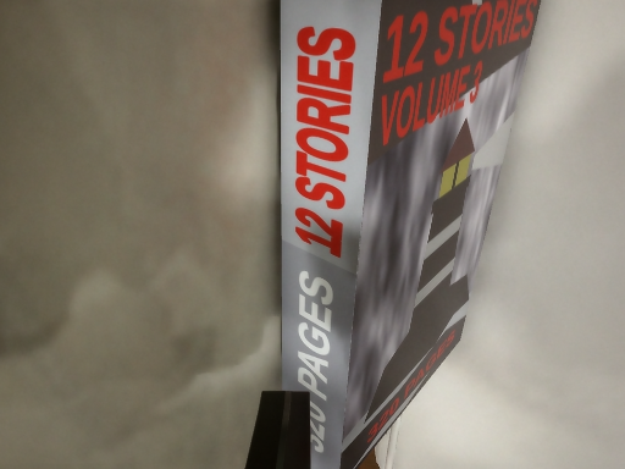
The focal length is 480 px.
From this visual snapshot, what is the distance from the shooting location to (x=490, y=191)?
0.623 feet

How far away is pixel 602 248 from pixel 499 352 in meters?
0.07

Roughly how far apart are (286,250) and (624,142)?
0.14 meters

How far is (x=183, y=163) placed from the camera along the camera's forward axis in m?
0.10

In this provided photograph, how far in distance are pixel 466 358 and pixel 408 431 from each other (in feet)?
0.25

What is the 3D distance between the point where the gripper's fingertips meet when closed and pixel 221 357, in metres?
0.04

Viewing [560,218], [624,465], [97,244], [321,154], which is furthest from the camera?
[624,465]

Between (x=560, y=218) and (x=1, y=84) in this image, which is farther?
(x=560, y=218)

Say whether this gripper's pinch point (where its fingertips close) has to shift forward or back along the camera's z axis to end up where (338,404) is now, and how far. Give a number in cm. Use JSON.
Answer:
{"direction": "forward", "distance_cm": 4.2}

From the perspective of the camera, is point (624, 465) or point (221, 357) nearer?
point (221, 357)

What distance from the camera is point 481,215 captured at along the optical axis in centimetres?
19.2

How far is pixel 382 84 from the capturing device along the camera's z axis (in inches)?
3.99

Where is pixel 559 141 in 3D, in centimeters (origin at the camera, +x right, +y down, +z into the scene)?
(9.6, -3.6, 18.6)

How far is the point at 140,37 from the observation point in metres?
0.09

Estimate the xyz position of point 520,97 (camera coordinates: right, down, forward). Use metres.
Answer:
(0.080, -0.053, 0.183)

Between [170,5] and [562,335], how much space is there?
214mm

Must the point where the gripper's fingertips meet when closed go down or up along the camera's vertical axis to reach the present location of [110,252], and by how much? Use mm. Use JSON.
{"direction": "up", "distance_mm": 40}

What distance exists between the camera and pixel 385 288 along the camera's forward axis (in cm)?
14.0

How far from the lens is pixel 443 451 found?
0.29 m

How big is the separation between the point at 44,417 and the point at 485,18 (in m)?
0.14

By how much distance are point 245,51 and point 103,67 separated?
1.43 inches

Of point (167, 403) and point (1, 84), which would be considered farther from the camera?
point (167, 403)

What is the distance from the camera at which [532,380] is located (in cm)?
23.8

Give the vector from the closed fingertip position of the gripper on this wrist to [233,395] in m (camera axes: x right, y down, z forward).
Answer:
(-0.018, 0.005, 0.038)

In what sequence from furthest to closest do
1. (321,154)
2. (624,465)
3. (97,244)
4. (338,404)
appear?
(624,465), (338,404), (321,154), (97,244)

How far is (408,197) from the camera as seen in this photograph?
5.15 inches

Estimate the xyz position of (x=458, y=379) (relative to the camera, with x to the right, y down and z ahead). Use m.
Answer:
(0.078, 0.077, 0.255)
